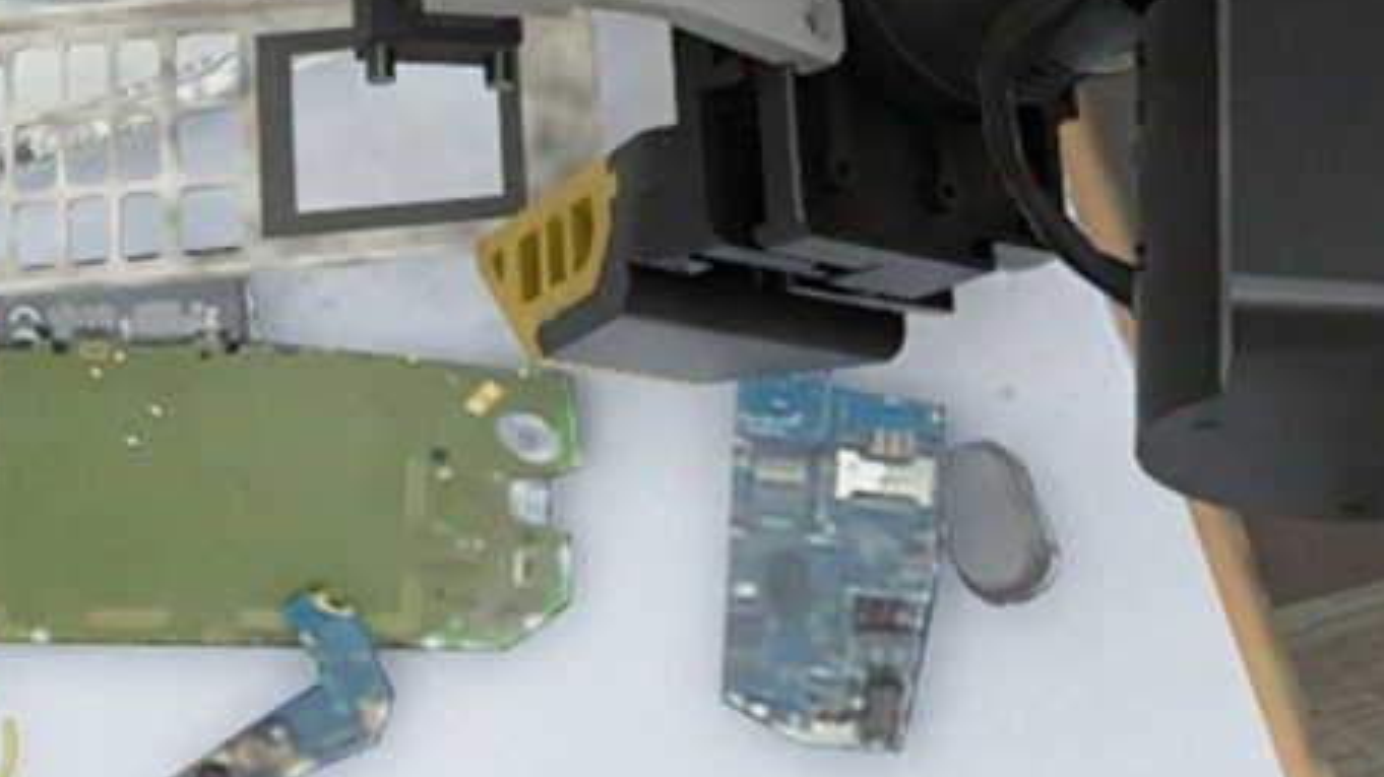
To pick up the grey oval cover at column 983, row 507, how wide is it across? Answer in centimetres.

1.9 centimeters.

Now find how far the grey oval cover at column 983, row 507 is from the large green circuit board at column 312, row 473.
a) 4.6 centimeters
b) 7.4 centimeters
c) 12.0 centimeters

c

